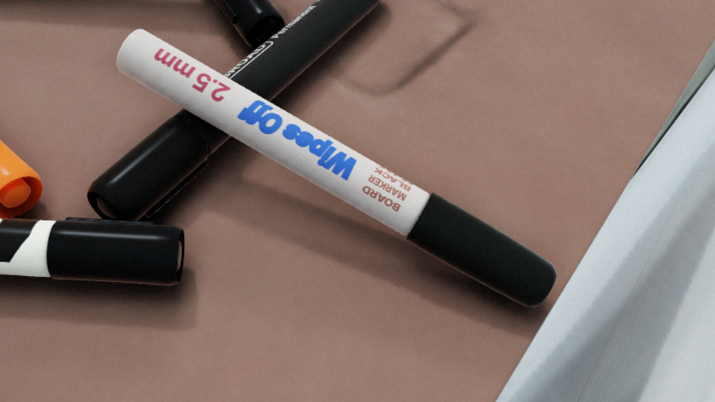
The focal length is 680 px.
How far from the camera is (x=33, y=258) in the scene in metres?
0.174

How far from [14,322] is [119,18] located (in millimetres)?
126

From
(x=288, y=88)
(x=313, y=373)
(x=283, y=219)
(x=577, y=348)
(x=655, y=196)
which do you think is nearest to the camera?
(x=313, y=373)

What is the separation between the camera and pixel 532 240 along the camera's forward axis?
22.0 centimetres

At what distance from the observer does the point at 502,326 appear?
0.199 meters

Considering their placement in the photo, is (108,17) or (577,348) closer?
(108,17)

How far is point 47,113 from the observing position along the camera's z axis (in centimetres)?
22.1

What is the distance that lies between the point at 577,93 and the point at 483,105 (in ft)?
0.137

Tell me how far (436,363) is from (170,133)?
0.101 m

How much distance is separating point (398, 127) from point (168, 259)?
0.326 ft

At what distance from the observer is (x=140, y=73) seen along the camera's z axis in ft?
0.649

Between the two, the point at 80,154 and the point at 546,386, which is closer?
the point at 80,154

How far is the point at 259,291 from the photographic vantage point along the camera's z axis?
194mm

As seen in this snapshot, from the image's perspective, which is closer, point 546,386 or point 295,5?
point 295,5

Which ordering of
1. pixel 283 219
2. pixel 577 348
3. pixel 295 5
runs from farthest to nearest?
pixel 577 348 > pixel 295 5 > pixel 283 219

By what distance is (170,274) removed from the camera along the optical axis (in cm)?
17.9

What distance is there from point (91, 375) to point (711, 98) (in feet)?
2.222

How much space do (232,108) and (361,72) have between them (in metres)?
0.074

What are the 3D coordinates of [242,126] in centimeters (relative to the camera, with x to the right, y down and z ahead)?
(-3.3, -2.1, 19.6)

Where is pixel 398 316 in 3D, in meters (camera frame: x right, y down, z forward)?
(0.012, 0.033, 0.196)

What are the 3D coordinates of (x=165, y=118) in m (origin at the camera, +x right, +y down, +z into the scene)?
(-0.064, -0.028, 0.227)

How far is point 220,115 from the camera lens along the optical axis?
0.644 ft

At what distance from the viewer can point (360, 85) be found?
0.251m
